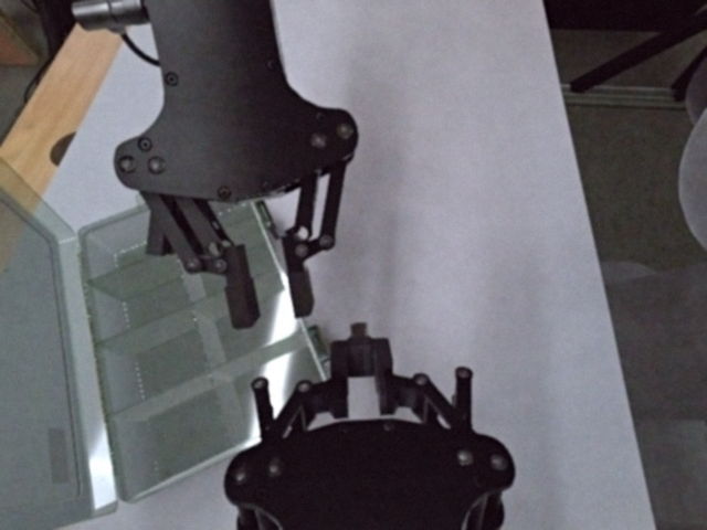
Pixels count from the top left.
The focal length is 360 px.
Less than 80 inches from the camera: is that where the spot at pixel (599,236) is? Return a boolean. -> True
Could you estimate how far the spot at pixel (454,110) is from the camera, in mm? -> The camera is 368 millimeters from the spot at pixel (454,110).
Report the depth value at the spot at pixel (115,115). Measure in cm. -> About 38.1 centimeters.
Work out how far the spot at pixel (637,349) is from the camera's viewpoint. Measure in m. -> 0.396 meters or so.
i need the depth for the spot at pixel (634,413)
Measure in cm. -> It's about 42.4 centimeters away.
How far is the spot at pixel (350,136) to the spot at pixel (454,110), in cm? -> That's roughly 27.5 centimeters.
